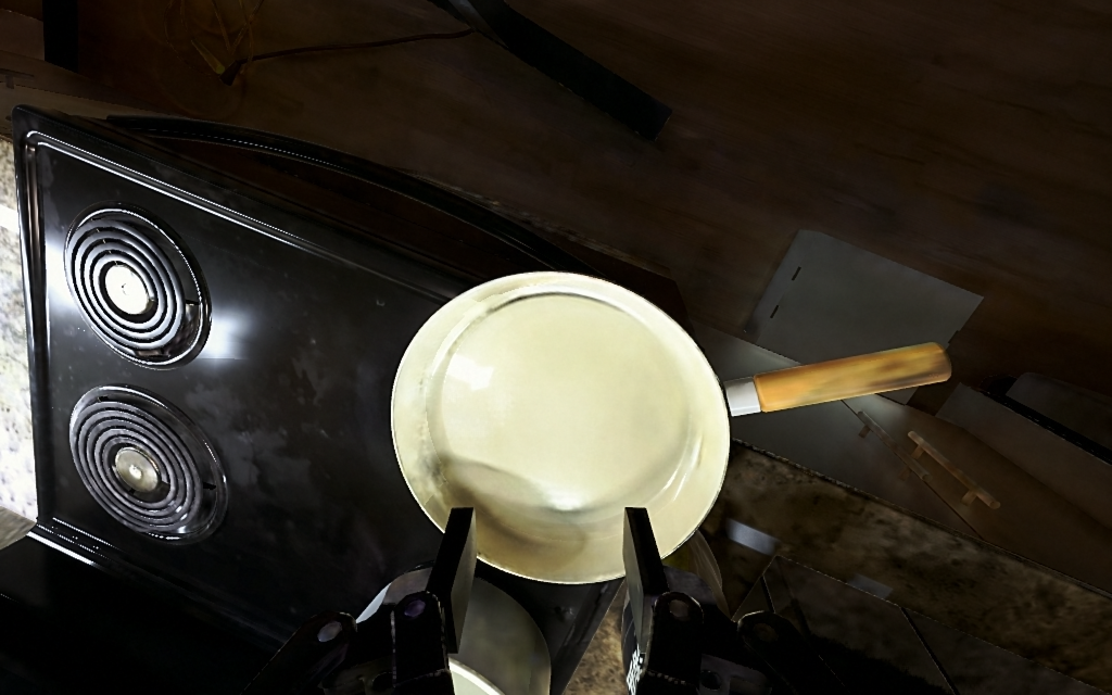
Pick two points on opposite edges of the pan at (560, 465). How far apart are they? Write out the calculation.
Physical size ≈ 29.7 cm
Edge pixels: (390, 427), (729, 427)
Apparent size = 729 − 390 = 339 px
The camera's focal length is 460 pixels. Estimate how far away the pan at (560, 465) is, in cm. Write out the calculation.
Depth = focal length × physical size ÷ apparent size = 460 × 29.7 ÷ 339 = 40.3 cm
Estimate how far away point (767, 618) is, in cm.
10.9
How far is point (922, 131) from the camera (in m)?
1.07
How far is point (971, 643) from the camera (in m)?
0.47
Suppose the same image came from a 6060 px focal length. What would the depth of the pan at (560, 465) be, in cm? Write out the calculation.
Depth = focal length × physical size ÷ apparent size = 6060 × 29.7 ÷ 339 = 530.9 cm
